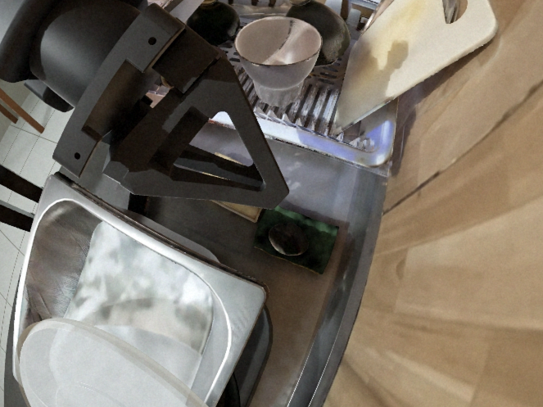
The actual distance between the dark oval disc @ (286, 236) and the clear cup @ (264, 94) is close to 203 mm.
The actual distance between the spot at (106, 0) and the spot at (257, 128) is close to 91 mm.
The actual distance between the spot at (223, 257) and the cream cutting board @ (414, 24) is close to 373 mm.
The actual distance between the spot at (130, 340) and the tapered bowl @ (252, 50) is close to 421 mm.
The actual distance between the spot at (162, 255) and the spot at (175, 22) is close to 190 mm.
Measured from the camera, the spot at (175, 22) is 60 mm away.
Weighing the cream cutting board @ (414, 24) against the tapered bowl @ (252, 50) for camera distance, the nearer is the cream cutting board.
